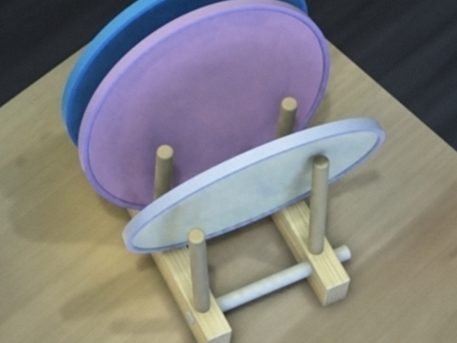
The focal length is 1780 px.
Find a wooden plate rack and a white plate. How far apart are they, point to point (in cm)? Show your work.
Wooden plate rack: at (188, 270), depth ≈ 78.8 cm
White plate: at (227, 192), depth ≈ 74.9 cm
Gap across the image ≈ 4.0 cm
Depth gap = 78.8 - 74.9 = 3.9 cm
Distance = sqrt(gap across the image^2 + depth gap^2) = sqrt(4.0^2 + 3.9^2) = 5.6 cm
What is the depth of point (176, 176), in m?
0.795
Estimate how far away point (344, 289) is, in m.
0.799
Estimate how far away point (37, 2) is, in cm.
197.8
